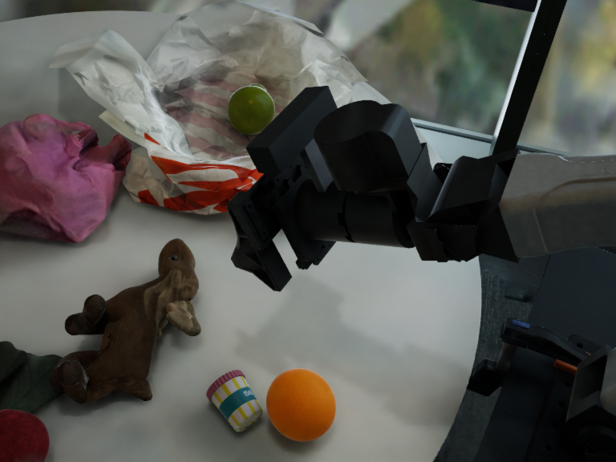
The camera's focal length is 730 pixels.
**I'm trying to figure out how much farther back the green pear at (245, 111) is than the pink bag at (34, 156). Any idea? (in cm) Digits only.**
14.5

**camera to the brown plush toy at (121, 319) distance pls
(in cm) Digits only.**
75.8

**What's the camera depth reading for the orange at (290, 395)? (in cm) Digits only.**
69.9

